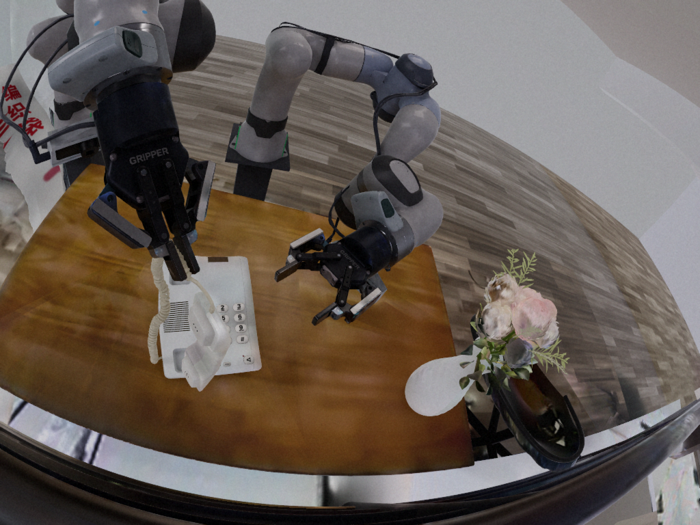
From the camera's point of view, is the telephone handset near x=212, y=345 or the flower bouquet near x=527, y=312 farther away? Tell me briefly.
The flower bouquet.

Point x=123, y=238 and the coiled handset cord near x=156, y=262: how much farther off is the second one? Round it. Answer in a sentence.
The coiled handset cord near x=156, y=262 sits 7 cm further back.

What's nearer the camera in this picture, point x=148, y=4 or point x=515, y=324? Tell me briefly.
Going with point x=148, y=4.

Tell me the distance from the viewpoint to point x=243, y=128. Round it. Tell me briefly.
About 81 cm from the camera.

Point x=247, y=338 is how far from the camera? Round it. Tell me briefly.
Looks like 50 cm.

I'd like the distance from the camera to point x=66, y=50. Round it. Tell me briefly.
Close to 44 cm.

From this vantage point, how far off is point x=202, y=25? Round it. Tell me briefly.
Approximately 26 cm.

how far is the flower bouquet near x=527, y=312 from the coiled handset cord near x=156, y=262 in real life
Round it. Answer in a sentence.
That's roughly 45 cm.

